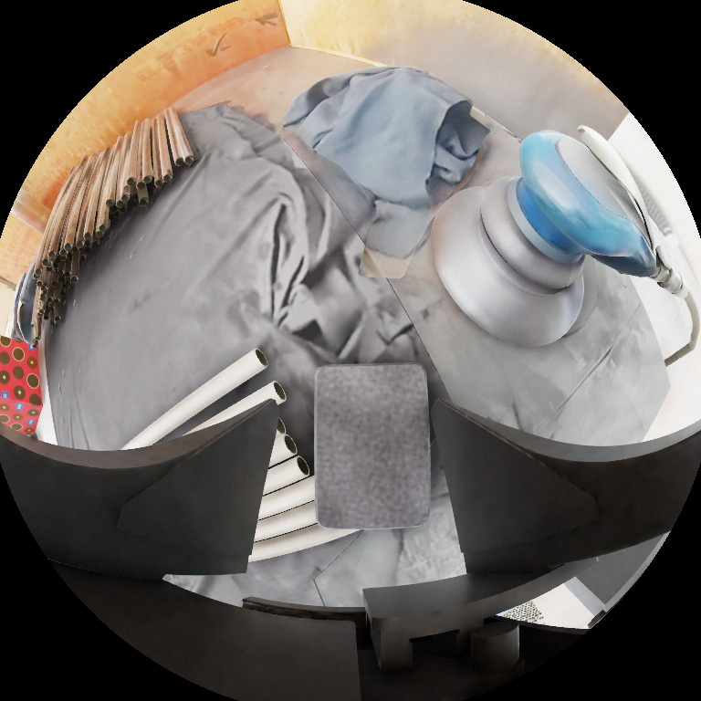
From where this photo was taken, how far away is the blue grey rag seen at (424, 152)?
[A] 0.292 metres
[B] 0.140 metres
[B] 0.140 metres
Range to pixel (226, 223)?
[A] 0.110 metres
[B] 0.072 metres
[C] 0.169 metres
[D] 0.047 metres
[C] 0.169 metres
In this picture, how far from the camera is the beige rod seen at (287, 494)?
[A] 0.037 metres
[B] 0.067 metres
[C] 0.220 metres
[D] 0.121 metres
[D] 0.121 metres
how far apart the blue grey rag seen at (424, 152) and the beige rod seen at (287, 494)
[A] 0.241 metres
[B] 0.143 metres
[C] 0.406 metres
[A] 0.241 metres
